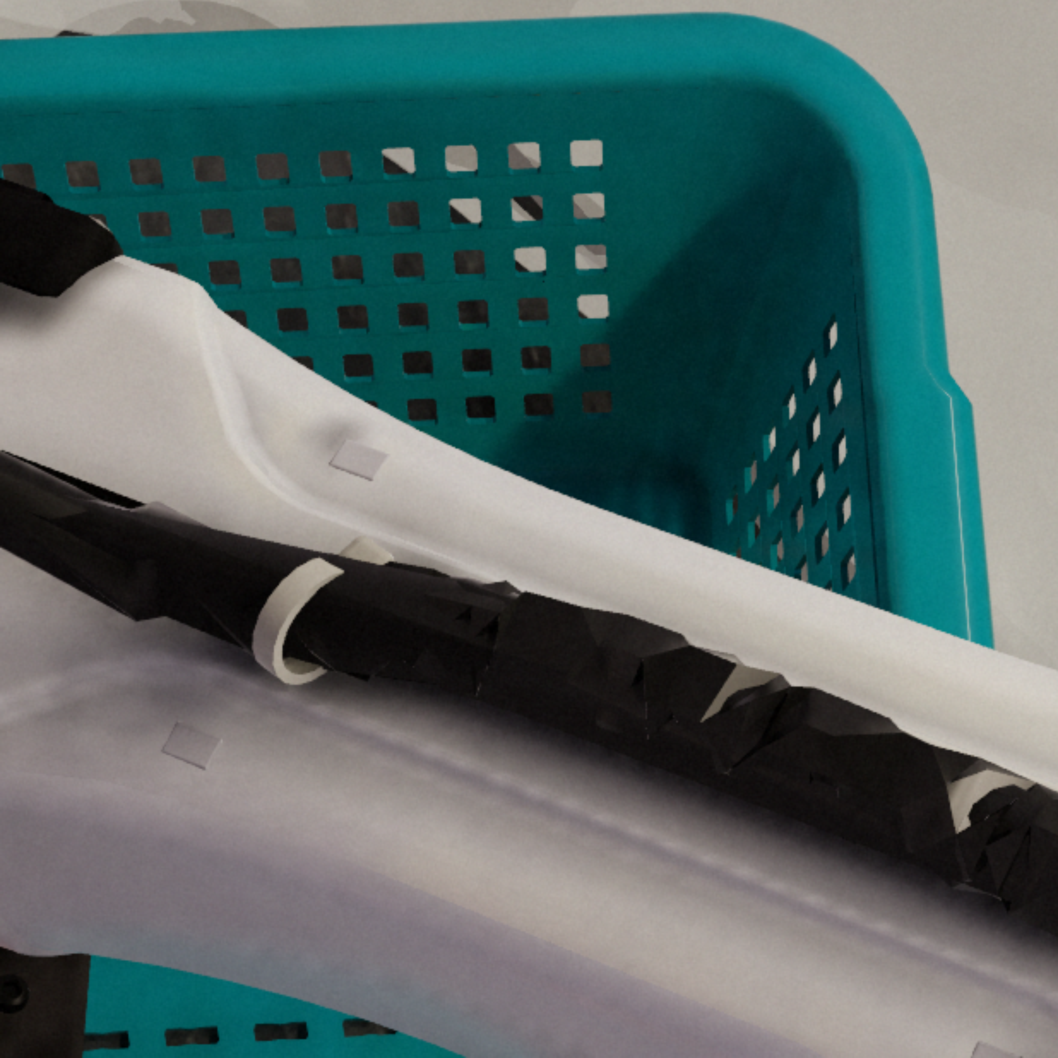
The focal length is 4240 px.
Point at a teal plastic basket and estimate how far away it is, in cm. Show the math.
Location: (764, 254)
Endpoints: (58, 37), (948, 358)
Size in the image = sqrt((948 - 58)^2 + (358 - 37)^2) = 946 px
Actual size ≈ 15.7 cm
Depth = focal length * actual size / size in the image = 4240 * 15.7 / 946 = 70.4 cm
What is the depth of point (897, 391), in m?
0.678
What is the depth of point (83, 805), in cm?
40.6
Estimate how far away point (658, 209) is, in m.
0.729
